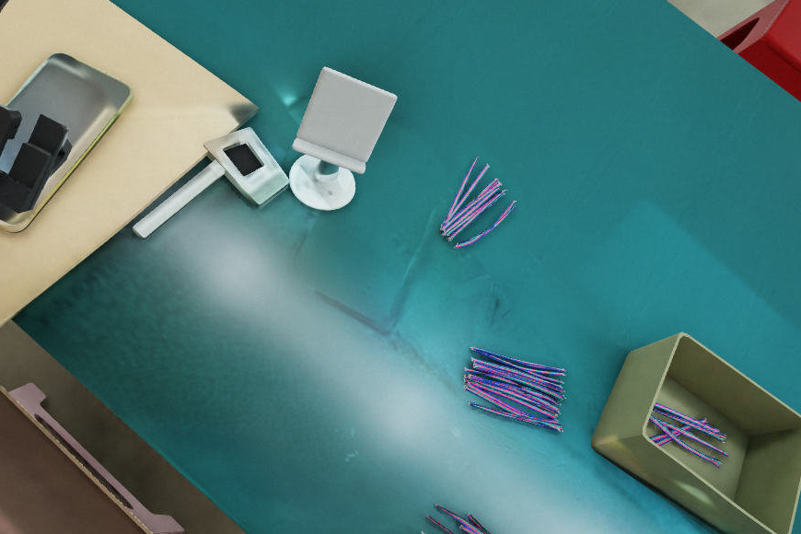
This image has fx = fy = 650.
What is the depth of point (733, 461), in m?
0.654
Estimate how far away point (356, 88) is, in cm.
54.7
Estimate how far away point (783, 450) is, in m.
0.619
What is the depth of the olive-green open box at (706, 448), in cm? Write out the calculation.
True size ≈ 13.9 cm
Edges: (669, 502), (754, 381)
Apparent size = √((754 − 669)² + (502 − 381)²) = 148 px
Distance = focal length × true size ÷ apparent size = 650 × 13.9 ÷ 148 = 61.0 cm
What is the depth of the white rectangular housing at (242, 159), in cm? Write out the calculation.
True size ≈ 8.2 cm
Edges: (224, 135), (272, 199)
Apparent size = √((272 − 224)² + (199 − 135)²) = 80 px
Distance = focal length × true size ÷ apparent size = 650 × 8.2 ÷ 80 = 66.6 cm
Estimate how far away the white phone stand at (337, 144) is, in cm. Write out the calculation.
True size ≈ 6.9 cm
Edges: (298, 128), (369, 157)
Apparent size = √((369 − 298)² + (157 − 128)²) = 77 px
Distance = focal length × true size ÷ apparent size = 650 × 6.9 ÷ 77 = 58.2 cm
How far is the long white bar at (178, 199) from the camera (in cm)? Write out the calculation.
True size ≈ 10.7 cm
Edges: (136, 234), (221, 165)
Apparent size = √((221 − 136)² + (234 − 165)²) = 109 px
Distance = focal length × true size ÷ apparent size = 650 × 10.7 ÷ 109 = 63.8 cm
